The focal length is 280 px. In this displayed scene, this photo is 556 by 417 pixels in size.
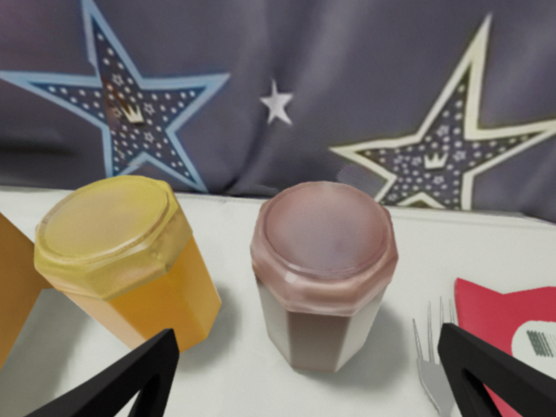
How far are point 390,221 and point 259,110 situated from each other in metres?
0.161

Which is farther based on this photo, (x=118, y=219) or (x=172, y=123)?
(x=172, y=123)

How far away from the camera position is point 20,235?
21.5 centimetres

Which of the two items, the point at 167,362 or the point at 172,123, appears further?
the point at 172,123

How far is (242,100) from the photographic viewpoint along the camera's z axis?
0.247 meters

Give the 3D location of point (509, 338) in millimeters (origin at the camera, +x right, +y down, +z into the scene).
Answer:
(152, 86, 172)

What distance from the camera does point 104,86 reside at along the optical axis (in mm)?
264

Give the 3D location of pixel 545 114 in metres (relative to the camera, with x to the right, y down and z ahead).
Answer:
(0.208, -0.072, 0.210)

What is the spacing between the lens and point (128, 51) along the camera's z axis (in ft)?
0.792

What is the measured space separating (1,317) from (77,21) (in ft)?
0.726

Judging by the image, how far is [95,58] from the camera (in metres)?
0.248

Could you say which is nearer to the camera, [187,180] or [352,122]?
[352,122]

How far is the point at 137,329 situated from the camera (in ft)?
0.511

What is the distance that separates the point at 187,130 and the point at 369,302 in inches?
9.12

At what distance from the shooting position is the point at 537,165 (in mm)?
240

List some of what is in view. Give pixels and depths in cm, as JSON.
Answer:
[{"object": "yellow honey jar", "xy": [174, 292], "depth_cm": 15.3}]

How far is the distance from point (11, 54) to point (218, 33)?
17.5 centimetres

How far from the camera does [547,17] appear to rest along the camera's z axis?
6.72 inches
